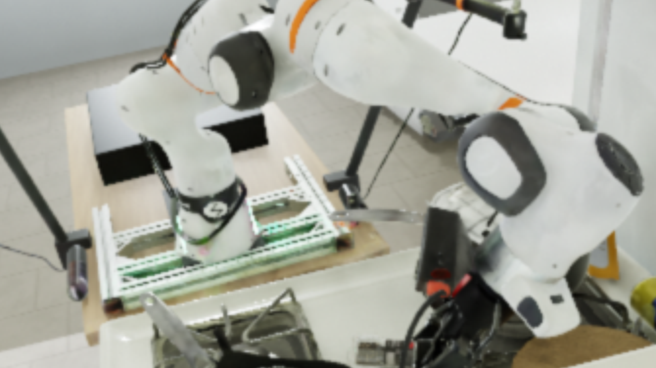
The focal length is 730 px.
What is the depth value of point (153,83)?
4.1 ft
Measure the straight-line distance from point (625,155) to point (284,214).
3.2 ft
What's the camera's distance to point (625,155)?
2.4 ft
Depth-wise, which is further back, point (324,275) or point (138,165)?
point (138,165)
depth from camera for point (494,202)
2.5 ft
Point (324,275) to point (294,198), how far?
1.8 ft
depth of point (284,214)
5.3 ft
